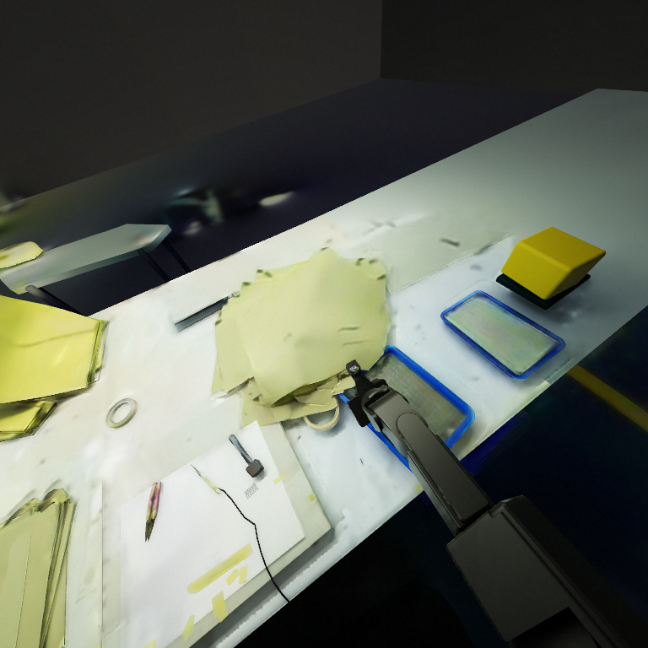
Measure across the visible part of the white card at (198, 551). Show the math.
Physical span ≈ 26.2 cm
Edge pixels: (160, 490), (228, 597)
Span in the image = √((228 − 160)² + (597 − 490)²) = 127 px
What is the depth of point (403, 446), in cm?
38.5
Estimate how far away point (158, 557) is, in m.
0.483
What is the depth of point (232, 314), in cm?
87.5
